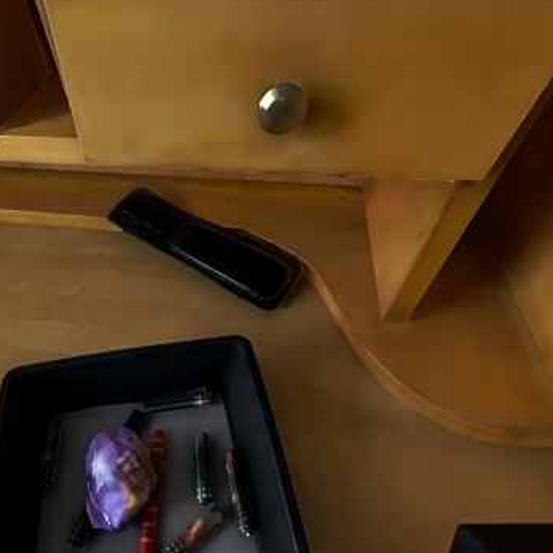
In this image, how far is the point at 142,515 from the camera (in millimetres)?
215

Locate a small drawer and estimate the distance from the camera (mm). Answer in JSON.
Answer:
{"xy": [164, 86], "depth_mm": 181}

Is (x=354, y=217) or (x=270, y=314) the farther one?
(x=354, y=217)

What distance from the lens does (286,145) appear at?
0.201 meters

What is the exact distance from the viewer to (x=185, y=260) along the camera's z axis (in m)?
0.362

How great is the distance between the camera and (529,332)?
0.338 metres

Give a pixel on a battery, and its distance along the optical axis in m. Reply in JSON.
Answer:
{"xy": [152, 403], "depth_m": 0.254}

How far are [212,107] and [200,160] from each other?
2.8 centimetres

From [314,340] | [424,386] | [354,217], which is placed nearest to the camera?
[424,386]

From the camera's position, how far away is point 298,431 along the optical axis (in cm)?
27.5

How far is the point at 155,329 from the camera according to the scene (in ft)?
1.044

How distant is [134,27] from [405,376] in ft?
0.879

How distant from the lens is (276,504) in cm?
20.1

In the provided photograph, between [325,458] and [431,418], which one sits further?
[431,418]

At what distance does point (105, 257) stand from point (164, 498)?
9.54 inches

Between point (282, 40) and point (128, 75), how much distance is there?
0.228 feet

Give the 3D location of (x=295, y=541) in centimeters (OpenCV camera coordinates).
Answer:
(0.8, 13.3, 18.2)

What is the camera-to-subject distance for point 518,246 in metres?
0.368

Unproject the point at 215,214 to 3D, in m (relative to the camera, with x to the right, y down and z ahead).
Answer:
(-0.070, -0.061, 0.404)
